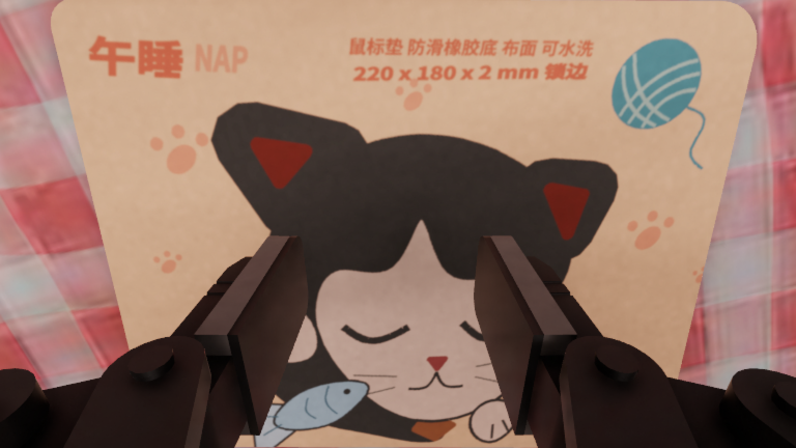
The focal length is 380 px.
In the hand cam, gripper up or down to aim squarely at pixel <703, 80>?
Up

How far left or right of the fingertips is pixel <456, 429>? Give it in cm.
3.1 centimetres to the right

Where do I need to move, side to side and up and down, to be pointing at pixel <393, 62>? Give it in cm.
0.0 centimetres to the right, 4.7 centimetres up

How far does the TCP still need to travel forward to reach the level of pixel <456, 429>? Give it in cm.
5.3 centimetres

Pixel <703, 80> sits on which side of the fingers, left or right?
Right

